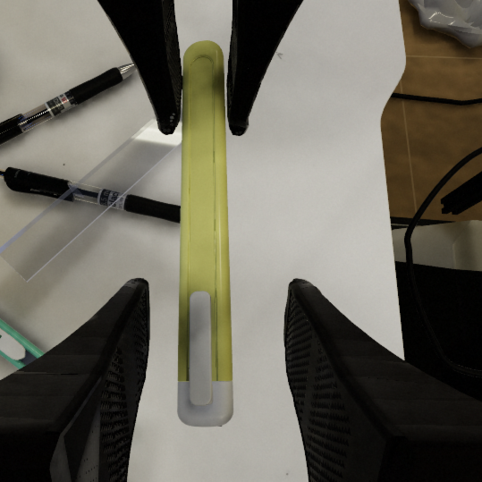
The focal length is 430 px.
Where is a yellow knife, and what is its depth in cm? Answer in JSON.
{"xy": [206, 370], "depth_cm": 11.3}
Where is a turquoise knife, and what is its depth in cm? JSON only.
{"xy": [13, 351], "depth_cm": 24.8}
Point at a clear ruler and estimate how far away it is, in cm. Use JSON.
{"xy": [111, 181], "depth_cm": 28.2}
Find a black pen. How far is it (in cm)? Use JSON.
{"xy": [102, 80], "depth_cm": 30.6}
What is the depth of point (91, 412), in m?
0.064
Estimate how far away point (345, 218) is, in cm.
29.0
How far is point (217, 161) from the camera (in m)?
0.135
